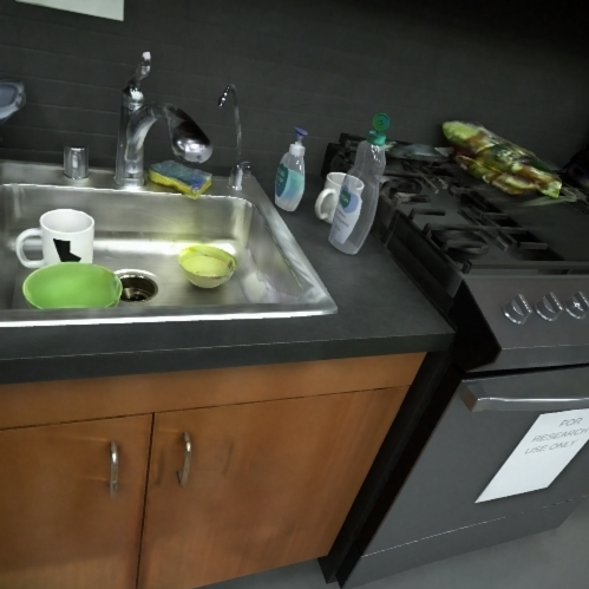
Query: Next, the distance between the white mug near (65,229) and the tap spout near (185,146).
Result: Roughly 0.349m in a straight line.
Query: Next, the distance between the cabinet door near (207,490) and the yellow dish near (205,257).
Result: Roughly 0.448m in a straight line.
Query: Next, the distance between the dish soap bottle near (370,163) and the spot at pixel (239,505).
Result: Roughly 0.681m in a straight line.
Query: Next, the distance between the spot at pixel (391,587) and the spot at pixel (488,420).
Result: Roughly 0.688m in a straight line.
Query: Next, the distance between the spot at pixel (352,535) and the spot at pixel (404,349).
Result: Roughly 0.582m in a straight line.
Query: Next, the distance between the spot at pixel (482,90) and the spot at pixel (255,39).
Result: Roughly 0.609m in a straight line.
